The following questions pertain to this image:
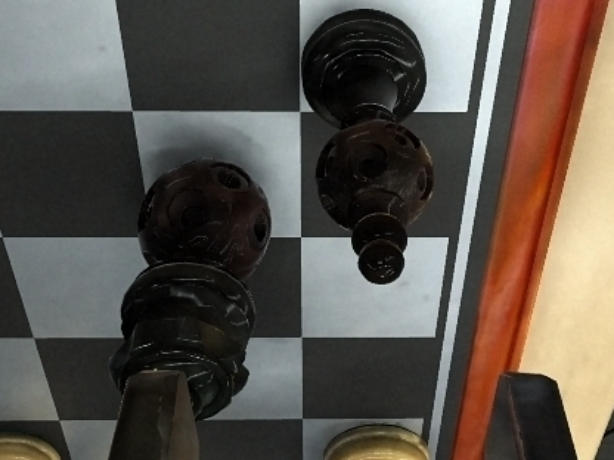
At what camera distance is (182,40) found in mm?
186

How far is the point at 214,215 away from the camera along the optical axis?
185 mm

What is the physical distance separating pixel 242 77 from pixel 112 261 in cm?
6.9

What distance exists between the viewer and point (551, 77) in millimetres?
192

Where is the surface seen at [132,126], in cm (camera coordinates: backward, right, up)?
(-20.1, -4.2, 2.5)

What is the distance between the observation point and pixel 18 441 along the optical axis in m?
0.28

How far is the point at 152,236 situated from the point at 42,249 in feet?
0.17

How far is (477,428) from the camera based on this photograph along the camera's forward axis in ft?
0.92

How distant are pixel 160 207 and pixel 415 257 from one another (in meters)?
0.08

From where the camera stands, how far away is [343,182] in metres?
0.15

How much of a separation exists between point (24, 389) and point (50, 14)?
0.13 meters

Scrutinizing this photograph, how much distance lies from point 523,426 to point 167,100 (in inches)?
4.88

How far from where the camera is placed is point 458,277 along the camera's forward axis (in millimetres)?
233

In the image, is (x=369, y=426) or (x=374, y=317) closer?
(x=374, y=317)

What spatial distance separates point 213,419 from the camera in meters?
0.28

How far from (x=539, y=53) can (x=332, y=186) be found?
70 mm

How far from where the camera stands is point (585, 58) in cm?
19.4

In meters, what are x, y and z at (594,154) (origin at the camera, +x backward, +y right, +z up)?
(-0.229, 0.080, 0.021)

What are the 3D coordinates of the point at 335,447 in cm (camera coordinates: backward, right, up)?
(-27.9, 1.0, -7.2)
